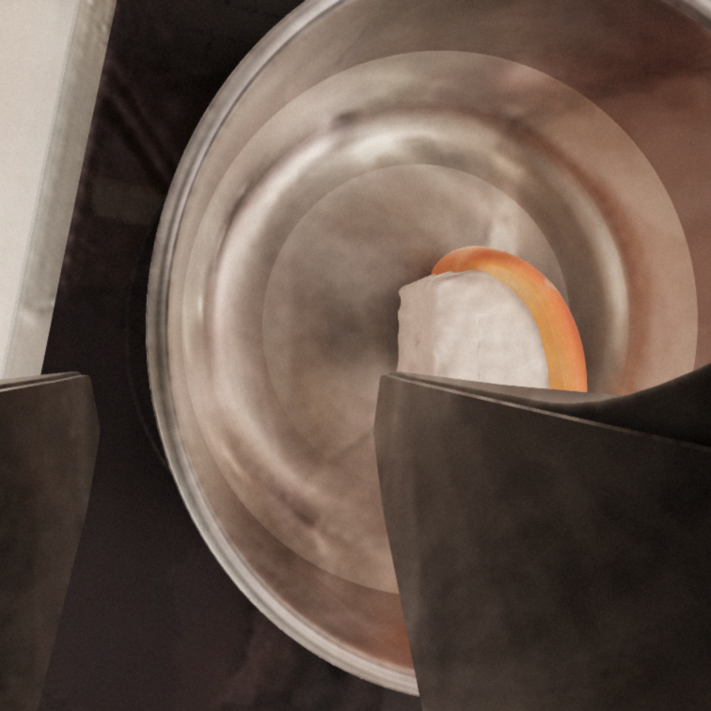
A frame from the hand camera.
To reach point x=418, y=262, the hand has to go right.
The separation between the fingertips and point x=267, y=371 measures 2.3 inches.
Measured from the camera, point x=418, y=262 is 7.3 inches away.
